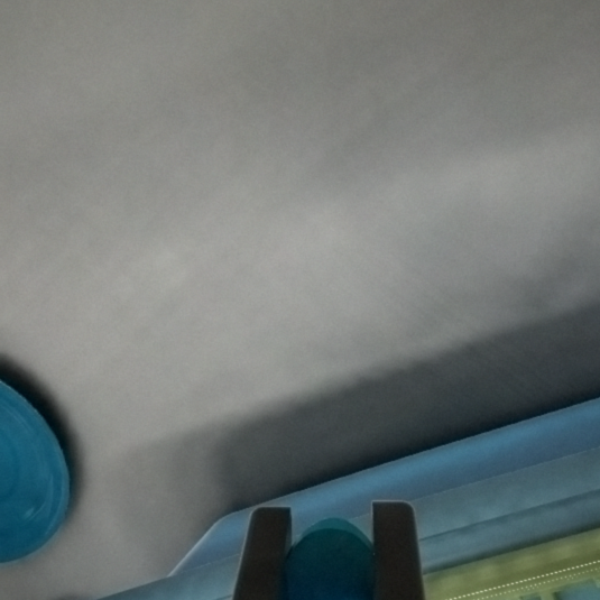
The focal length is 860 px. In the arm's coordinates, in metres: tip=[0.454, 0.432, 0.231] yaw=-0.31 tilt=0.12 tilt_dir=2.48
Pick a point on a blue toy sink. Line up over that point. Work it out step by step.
Blue toy sink: at (518, 522)
Spot straight below the gripper: (406, 239)
Offset right in the image ≈ 0.038 m
Offset up in the image ≈ -0.051 m
Image right, in the arm's axes = (cos(yaw), sin(yaw)) = (cos(-0.31), sin(-0.31)) = (0.952, -0.305)
Image up, in the arm's axes = (-sin(yaw), cos(yaw)) = (0.305, 0.952)
Move = offset right × image right + offset up × image up = 0.038 × (0.952, -0.305) + (-0.051) × (0.305, 0.952) = (0.021, -0.060) m
New position = tip + move = (0.454, 0.432) + (0.021, -0.060) = (0.475, 0.372) m
Length of the move = √(0.021² + (-0.060)²) = 0.064 m
Lined up already (within 0.02 m)? 0.064 ≥ 0.02, so no
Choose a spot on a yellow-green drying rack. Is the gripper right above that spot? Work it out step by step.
Yellow-green drying rack: at (474, 591)
Spot straight below the gripper: (406, 239)
Offset right in the image ≈ 0.027 m
Offset up in the image ≈ -0.067 m
Image right, in the arm's axes = (cos(yaw), sin(yaw)) = (cos(-0.31), sin(-0.31)) = (0.952, -0.305)
Image up, in the arm's axes = (-sin(yaw), cos(yaw)) = (0.305, 0.952)
Move = offset right × image right + offset up × image up = 0.027 × (0.952, -0.305) + (-0.067) × (0.305, 0.952) = (0.005, -0.072) m
New position = tip + move = (0.454, 0.432) + (0.005, -0.072) = (0.459, 0.360) m
Length of the move = √(0.005² + (-0.072)²) = 0.072 m
Lined up (within 0.02 m)? 0.072 ≥ 0.02, so no
